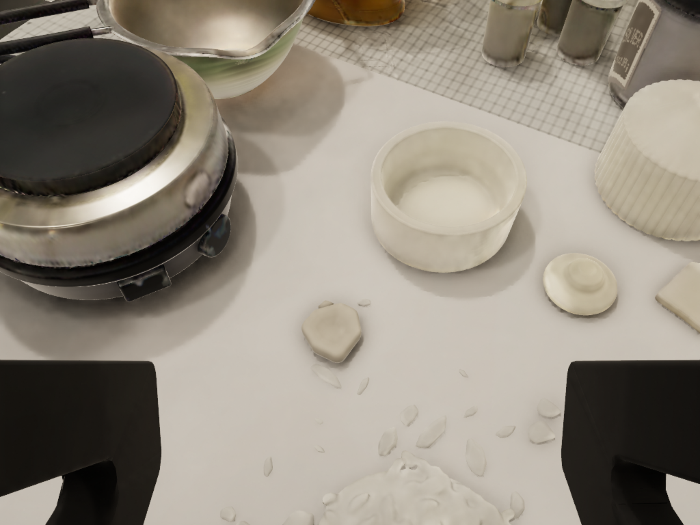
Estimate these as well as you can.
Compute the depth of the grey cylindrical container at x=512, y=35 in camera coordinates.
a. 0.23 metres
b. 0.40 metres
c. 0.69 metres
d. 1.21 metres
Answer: b
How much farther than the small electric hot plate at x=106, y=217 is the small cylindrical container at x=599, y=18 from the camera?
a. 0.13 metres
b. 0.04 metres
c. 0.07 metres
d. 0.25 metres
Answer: a
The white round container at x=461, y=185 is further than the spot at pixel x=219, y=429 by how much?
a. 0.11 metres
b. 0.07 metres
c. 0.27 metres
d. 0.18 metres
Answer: b
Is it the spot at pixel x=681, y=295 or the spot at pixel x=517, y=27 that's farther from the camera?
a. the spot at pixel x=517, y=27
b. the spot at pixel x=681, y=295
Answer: a
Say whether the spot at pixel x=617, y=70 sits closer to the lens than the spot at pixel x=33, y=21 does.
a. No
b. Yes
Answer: b
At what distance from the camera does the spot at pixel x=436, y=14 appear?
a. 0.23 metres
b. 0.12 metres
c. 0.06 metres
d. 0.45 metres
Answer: d
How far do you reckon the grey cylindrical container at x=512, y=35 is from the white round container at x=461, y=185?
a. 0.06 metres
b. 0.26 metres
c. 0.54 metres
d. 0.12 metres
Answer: d
